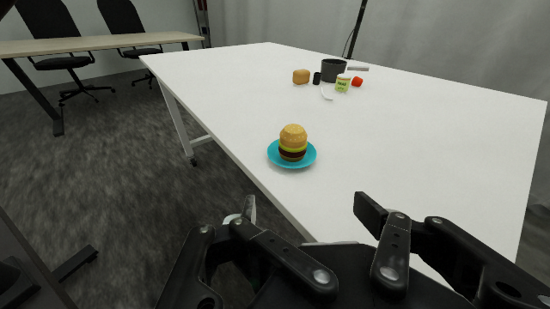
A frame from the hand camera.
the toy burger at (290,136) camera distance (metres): 0.31
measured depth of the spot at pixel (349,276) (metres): 0.07
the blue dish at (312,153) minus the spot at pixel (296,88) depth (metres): -0.30
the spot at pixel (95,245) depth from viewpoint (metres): 1.00
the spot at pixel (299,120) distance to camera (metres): 0.47
